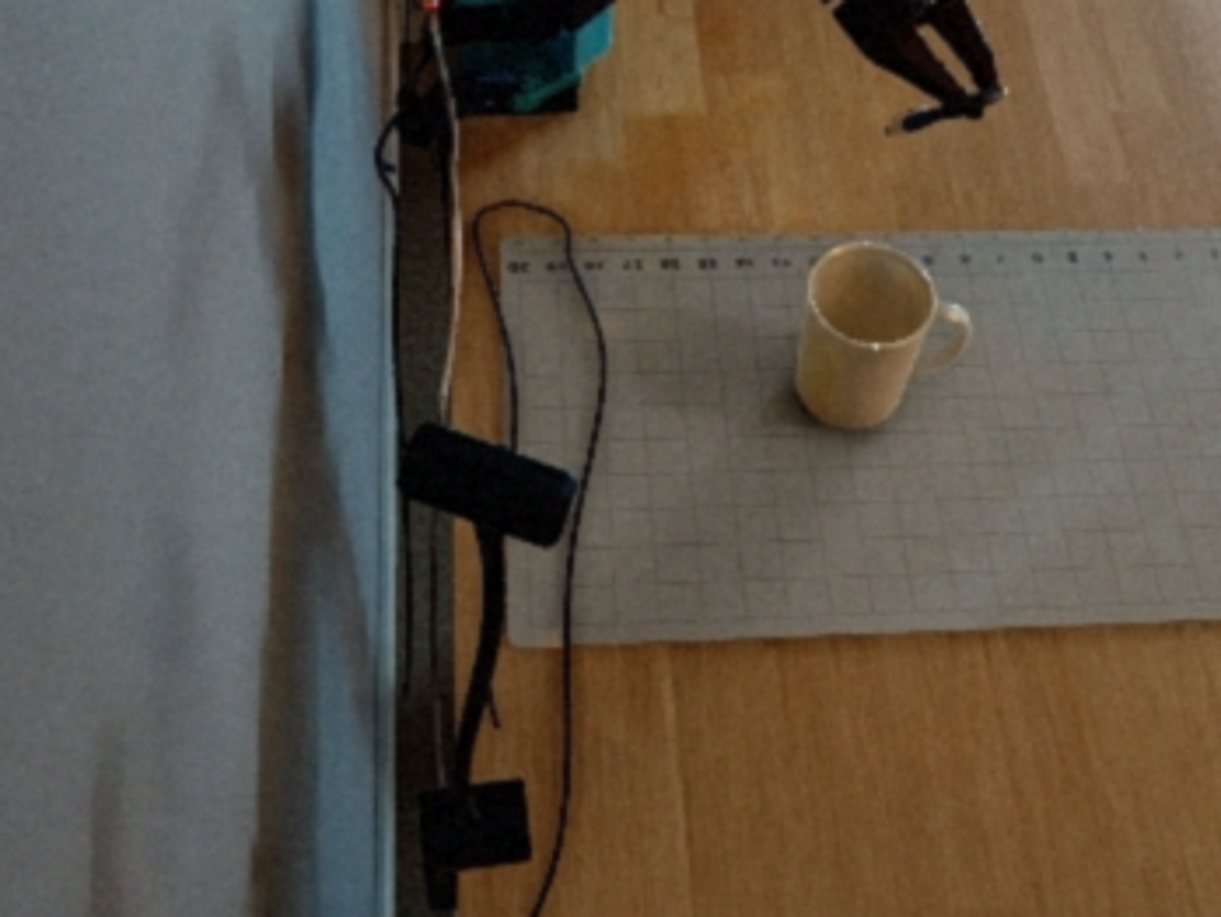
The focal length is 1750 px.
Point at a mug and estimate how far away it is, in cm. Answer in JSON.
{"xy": [851, 309], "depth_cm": 111.6}
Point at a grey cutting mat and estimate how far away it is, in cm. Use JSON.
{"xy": [1142, 369], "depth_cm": 115.5}
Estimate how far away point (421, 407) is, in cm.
217.6
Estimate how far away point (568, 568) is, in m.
1.03
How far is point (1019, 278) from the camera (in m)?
1.19
